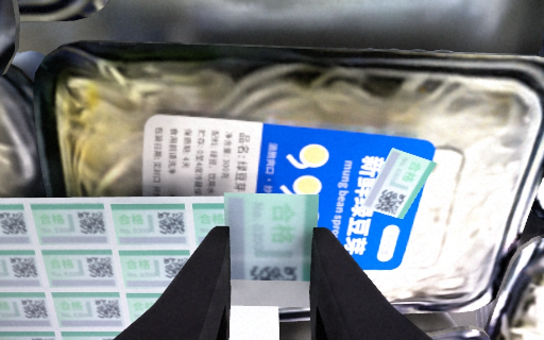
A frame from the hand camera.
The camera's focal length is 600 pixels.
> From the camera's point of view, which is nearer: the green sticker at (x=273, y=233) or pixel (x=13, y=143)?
the green sticker at (x=273, y=233)
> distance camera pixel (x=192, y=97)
around 8.3 inches
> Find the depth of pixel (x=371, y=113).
around 8.2 inches
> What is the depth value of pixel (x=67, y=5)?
around 8.0 inches
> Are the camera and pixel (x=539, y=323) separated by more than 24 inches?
nope
